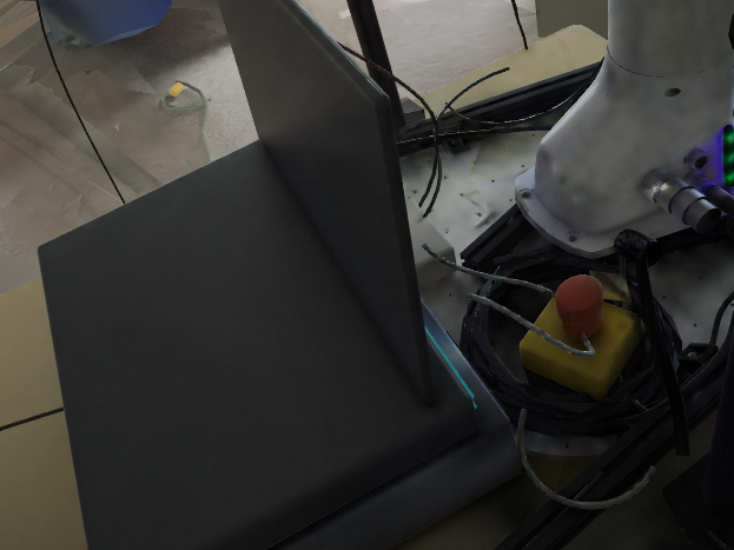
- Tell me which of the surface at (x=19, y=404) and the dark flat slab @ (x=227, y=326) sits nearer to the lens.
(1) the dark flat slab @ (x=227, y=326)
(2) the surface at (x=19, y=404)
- (1)
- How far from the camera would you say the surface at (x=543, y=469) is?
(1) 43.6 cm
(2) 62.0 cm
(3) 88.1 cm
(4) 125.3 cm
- (2)
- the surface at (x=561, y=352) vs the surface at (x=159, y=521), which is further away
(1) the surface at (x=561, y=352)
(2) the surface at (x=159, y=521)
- (1)
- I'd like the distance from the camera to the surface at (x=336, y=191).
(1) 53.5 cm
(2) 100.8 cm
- (1)
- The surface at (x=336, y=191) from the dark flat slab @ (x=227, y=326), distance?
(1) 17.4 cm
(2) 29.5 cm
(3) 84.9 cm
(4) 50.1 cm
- (1)
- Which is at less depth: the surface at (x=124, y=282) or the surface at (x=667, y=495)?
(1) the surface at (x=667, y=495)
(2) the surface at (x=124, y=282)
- (1)
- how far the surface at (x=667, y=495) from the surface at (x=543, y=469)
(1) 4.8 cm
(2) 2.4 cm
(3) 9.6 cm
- (3)
